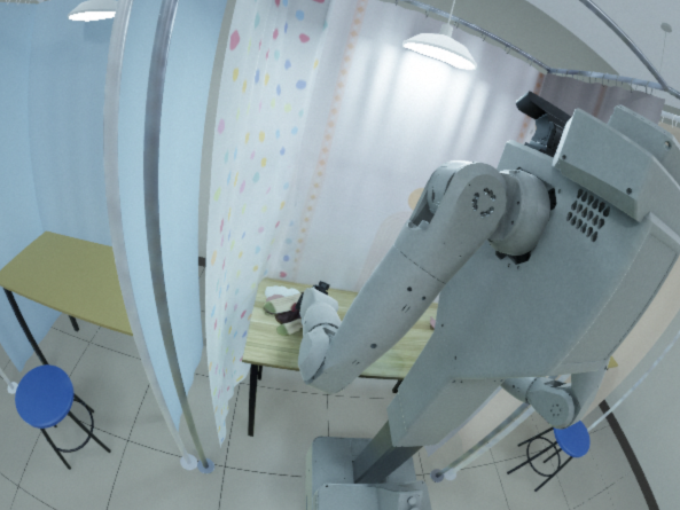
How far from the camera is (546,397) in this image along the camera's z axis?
2.004 ft

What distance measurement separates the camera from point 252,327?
3.629 ft

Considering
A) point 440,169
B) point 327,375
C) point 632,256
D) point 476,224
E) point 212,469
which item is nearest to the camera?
point 632,256

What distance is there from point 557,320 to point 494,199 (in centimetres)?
20.8

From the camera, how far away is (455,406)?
69.1 centimetres

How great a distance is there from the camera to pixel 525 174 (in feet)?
1.450

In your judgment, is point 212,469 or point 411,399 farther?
point 212,469

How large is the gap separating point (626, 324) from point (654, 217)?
0.205m

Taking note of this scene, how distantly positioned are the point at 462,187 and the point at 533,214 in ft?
0.448

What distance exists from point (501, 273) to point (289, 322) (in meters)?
0.846

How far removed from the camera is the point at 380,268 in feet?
1.619

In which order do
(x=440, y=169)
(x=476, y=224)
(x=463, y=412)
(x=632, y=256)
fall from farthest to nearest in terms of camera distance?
1. (x=463, y=412)
2. (x=440, y=169)
3. (x=476, y=224)
4. (x=632, y=256)

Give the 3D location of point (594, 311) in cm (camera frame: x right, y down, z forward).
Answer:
(34.0, 7.6, 30.0)

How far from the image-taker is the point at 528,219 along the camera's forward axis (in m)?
0.421

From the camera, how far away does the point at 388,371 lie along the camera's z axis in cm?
107.7

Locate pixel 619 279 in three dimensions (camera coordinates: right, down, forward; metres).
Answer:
(0.358, 0.032, 0.270)

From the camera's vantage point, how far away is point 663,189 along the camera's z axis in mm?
215

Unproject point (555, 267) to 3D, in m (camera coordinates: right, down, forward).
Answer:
(0.333, 0.021, 0.387)

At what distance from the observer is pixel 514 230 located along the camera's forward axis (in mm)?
439

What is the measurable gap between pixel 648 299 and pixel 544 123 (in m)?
0.405

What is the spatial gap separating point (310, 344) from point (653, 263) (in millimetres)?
626

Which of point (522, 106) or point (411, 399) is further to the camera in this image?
point (411, 399)
